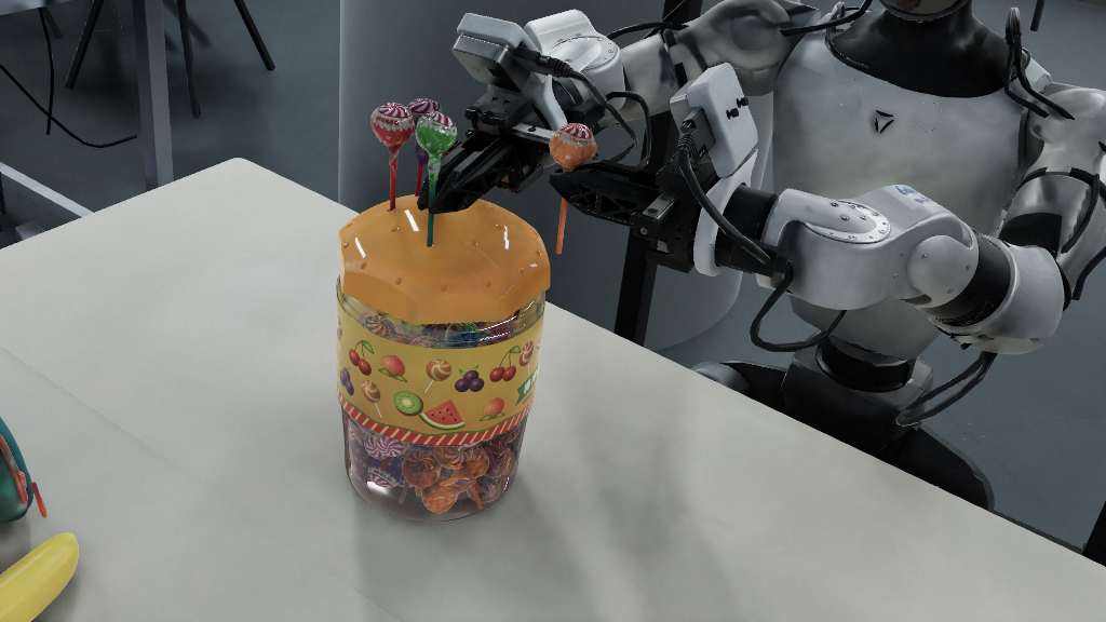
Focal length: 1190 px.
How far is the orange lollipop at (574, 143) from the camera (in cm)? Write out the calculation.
Actual size ≈ 2.8 cm
Opposite edges: (553, 158), (591, 132)
Size in pixels = √((591 − 553)² + (158 − 132)²) = 46 px
Depth = focal length × actual size ÷ size in pixels = 1190 × 2.8 ÷ 46 = 72.4 cm
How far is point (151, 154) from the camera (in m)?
2.438
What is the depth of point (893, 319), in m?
1.058
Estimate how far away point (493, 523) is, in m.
0.895
